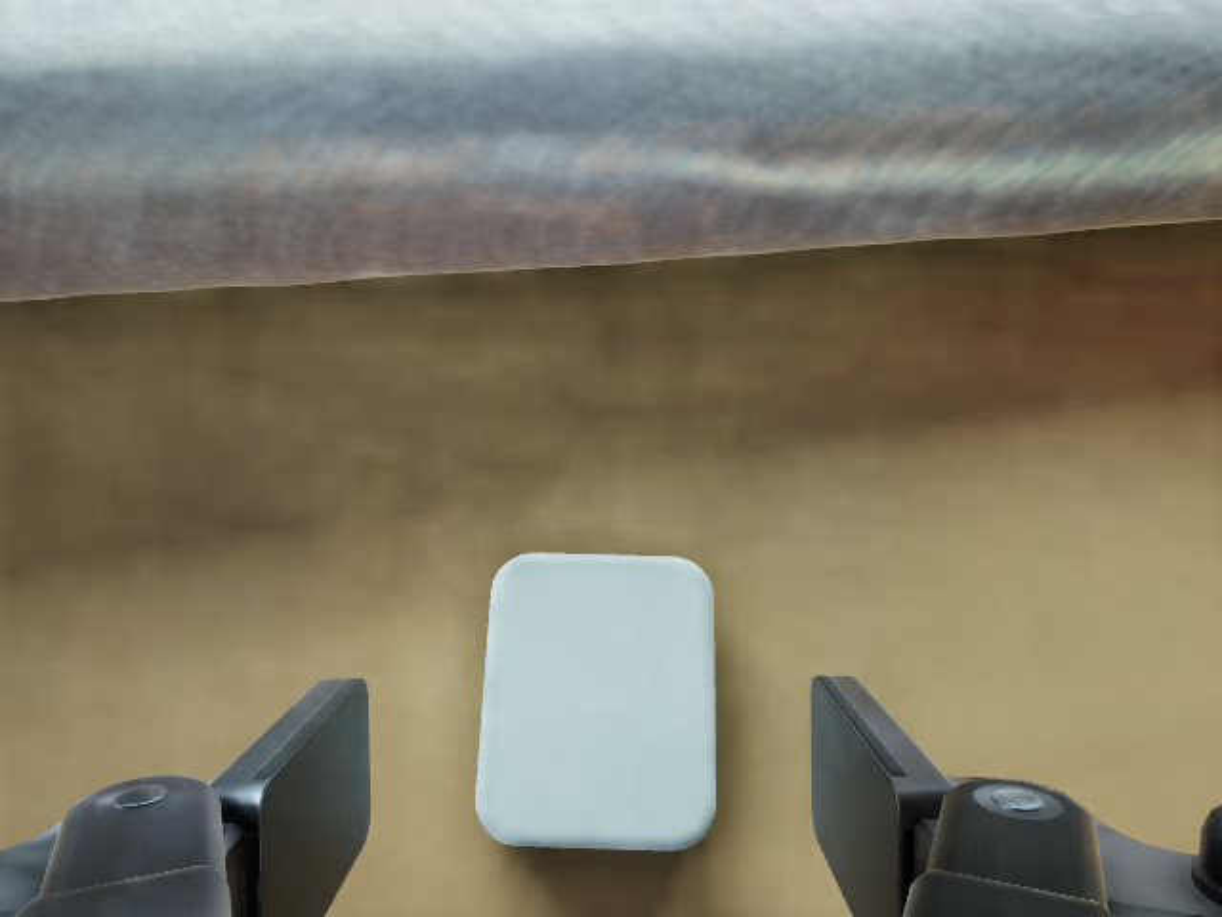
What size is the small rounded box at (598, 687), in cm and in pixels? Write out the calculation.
Actual size: about 5.2 cm
Edge pixels: (594, 848), (602, 554)
Apparent size = sqrt((602 - 594)^2 + (848 - 554)^2) = 294 px
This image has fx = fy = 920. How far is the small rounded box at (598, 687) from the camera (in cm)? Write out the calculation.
Distance from the camera = focal length * actual size / apparent size = 920 * 5.2 / 294 = 16.3 cm
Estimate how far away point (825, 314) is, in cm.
21.9
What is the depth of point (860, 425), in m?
0.209
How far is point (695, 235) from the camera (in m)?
0.193
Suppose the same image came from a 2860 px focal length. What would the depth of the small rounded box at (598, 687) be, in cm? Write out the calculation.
Distance from the camera = focal length * actual size / apparent size = 2860 * 5.2 / 294 = 50.6 cm
